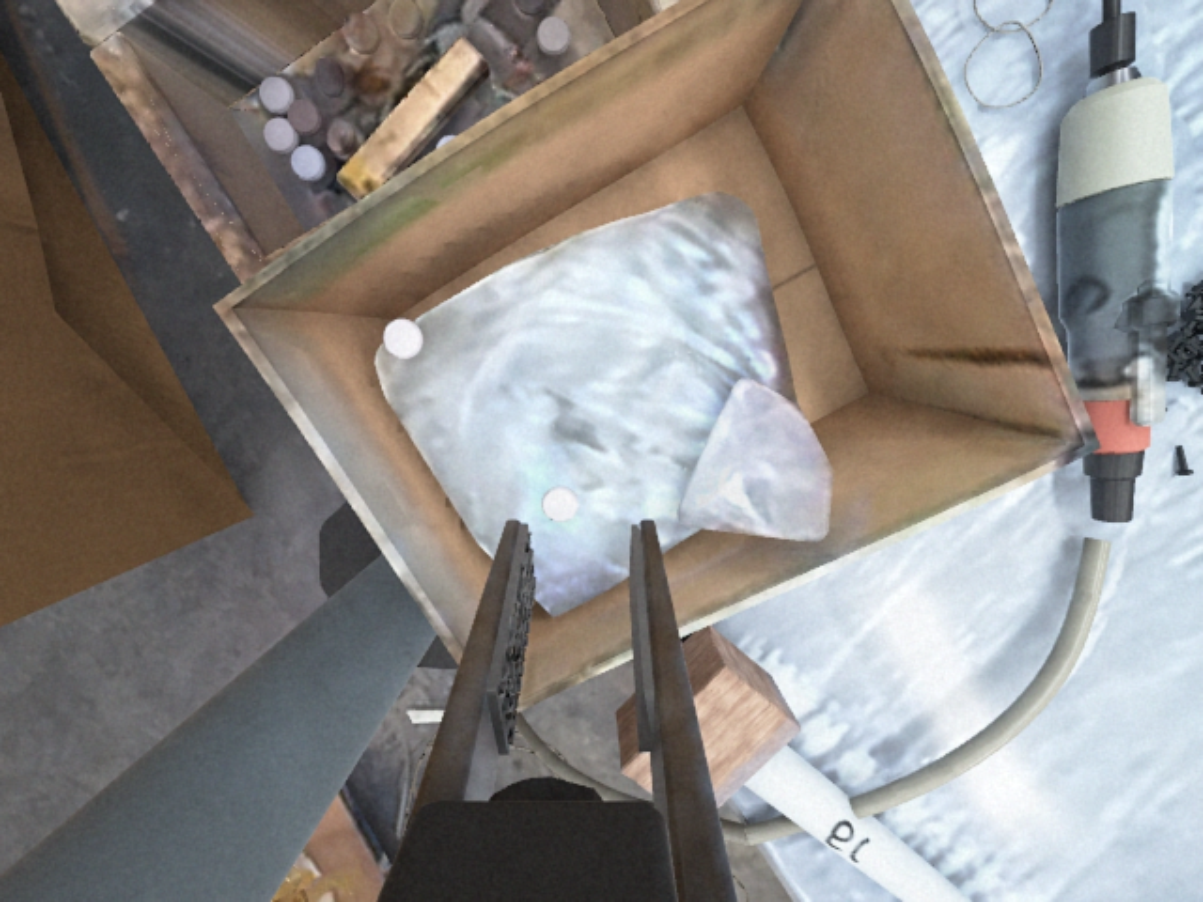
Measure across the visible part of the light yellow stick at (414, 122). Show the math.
Actual size ≈ 9.1 cm
Opposite edges: (351, 194), (477, 52)
Size in pixels = √((477 − 351)² + (194 − 52)²) = 190 px
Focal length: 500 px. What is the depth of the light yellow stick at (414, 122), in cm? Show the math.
Distance from the camera = focal length × actual size ÷ size in pixels = 500 × 9.1 ÷ 190 = 23.9 cm
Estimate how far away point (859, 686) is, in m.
0.335
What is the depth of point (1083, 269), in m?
0.265
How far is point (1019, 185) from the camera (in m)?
0.283
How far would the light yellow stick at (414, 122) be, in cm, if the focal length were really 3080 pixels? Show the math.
Distance from the camera = focal length × actual size ÷ size in pixels = 3080 × 9.1 ÷ 190 = 147.5 cm
